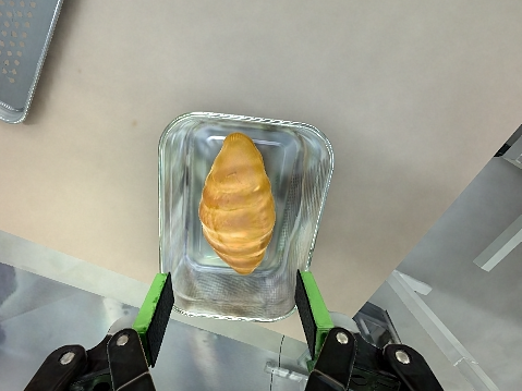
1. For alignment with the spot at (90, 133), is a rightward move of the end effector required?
no
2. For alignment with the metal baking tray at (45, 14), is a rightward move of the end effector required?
no
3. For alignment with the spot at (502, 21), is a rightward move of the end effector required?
yes
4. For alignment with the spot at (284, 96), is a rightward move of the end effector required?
yes
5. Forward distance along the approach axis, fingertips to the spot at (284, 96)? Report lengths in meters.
roughly 0.101 m
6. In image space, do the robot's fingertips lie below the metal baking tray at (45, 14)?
yes
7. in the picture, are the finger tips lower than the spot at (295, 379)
no
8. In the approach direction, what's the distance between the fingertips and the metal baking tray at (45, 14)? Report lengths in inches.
roughly 3.9 in
